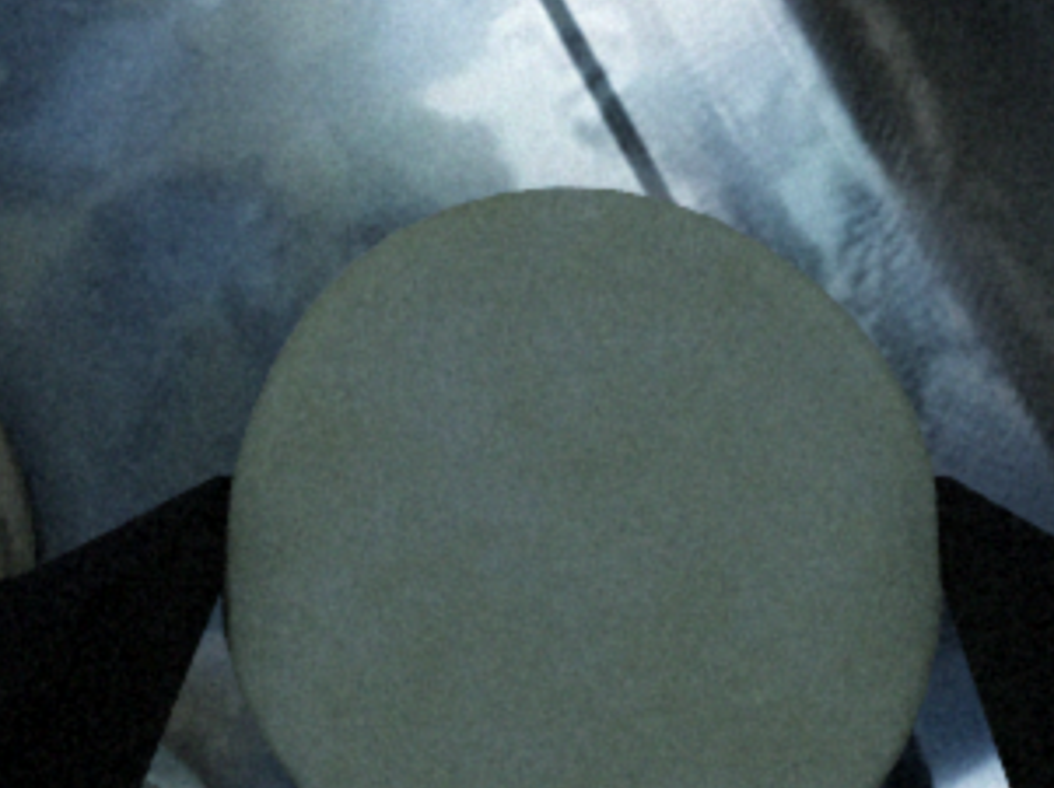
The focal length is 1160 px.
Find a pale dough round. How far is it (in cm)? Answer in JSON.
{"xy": [565, 425], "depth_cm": 11.6}
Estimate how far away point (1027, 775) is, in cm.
9.0
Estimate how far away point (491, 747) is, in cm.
11.2
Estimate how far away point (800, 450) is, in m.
0.116
